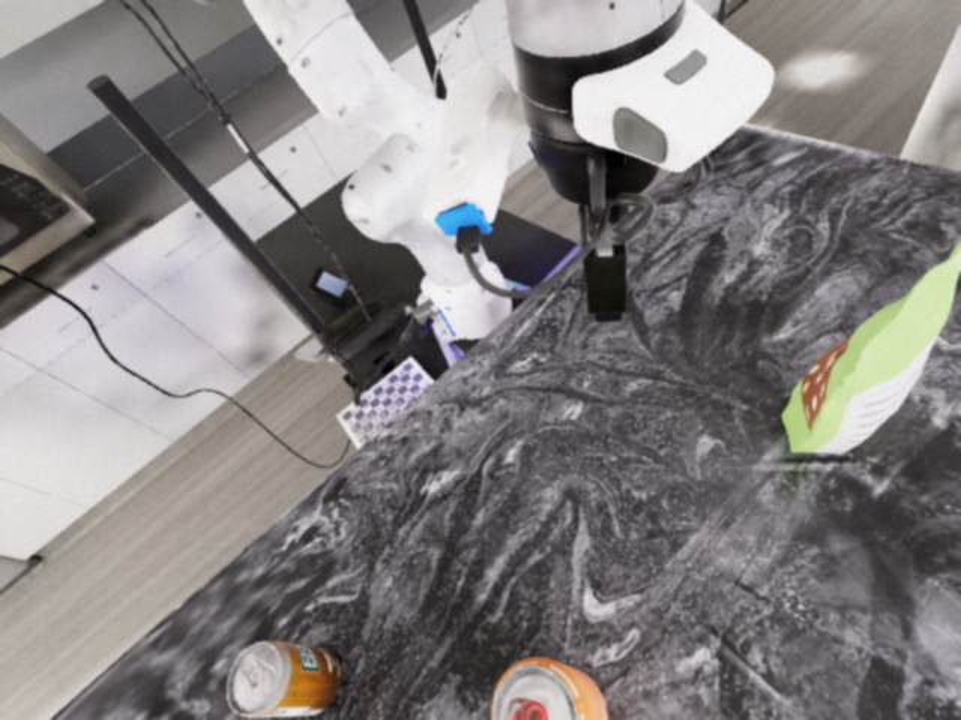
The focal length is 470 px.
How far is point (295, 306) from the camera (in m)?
1.072
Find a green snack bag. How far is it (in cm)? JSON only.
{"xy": [877, 356], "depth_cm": 35.0}
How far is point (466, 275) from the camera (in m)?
0.813
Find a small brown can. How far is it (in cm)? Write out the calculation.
Location: (286, 690)
Opposite edges: (228, 679), (340, 679)
Size in the image = 340 - 228 = 112 px
Real size ≈ 10.8 cm
Depth = focal length · real size / size in the image = 470 · 10.8 / 112 = 45.3 cm
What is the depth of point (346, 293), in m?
1.168
